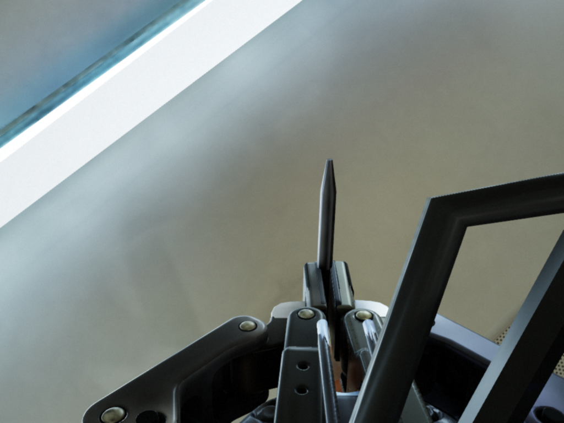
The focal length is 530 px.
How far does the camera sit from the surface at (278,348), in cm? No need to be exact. 16 centimetres
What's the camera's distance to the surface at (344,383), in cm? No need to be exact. 17 centimetres
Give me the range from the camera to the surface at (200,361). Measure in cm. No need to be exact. 14 centimetres
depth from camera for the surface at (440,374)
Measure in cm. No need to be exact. 17 centimetres
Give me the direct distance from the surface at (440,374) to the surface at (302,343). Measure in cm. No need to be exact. 5 centimetres
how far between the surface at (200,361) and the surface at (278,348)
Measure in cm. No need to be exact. 3 centimetres
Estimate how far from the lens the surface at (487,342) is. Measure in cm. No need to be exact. 15 centimetres
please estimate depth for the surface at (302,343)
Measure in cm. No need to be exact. 15 centimetres
